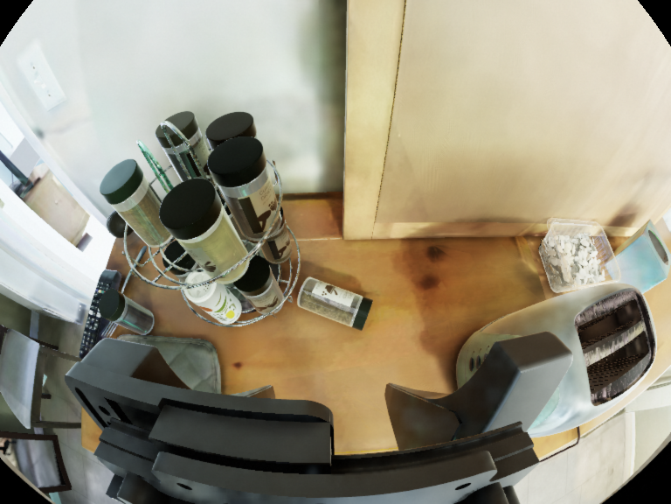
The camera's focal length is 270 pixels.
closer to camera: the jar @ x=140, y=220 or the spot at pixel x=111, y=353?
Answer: the spot at pixel x=111, y=353
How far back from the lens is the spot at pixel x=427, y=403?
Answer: 8 cm
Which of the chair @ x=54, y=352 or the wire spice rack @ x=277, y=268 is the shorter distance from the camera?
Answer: the wire spice rack
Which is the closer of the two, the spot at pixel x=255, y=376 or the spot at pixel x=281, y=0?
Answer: the spot at pixel x=281, y=0
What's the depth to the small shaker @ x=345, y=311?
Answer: 33 cm
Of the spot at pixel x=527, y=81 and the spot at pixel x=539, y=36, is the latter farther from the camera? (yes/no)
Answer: no
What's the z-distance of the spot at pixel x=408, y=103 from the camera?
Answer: 23 cm
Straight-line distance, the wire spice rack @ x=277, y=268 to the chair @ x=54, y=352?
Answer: 146 cm
